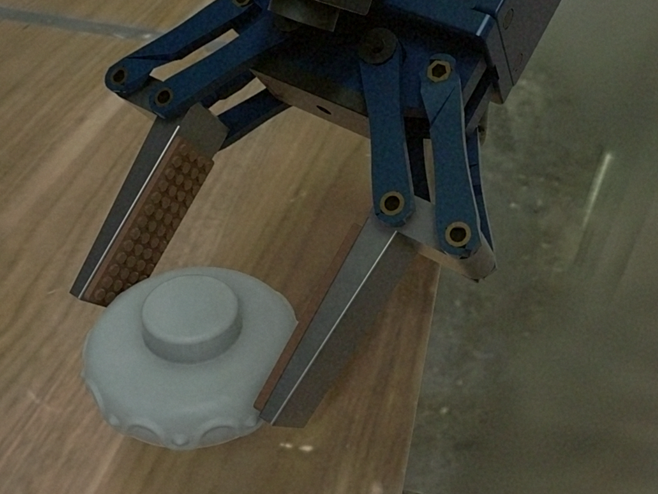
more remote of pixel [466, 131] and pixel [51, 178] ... Pixel [51, 178]
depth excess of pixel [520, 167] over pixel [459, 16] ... 25.0 inches
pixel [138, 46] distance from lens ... 21.2 inches
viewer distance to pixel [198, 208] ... 15.7 inches
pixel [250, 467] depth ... 11.1 inches
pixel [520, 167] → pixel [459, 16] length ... 26.0 inches
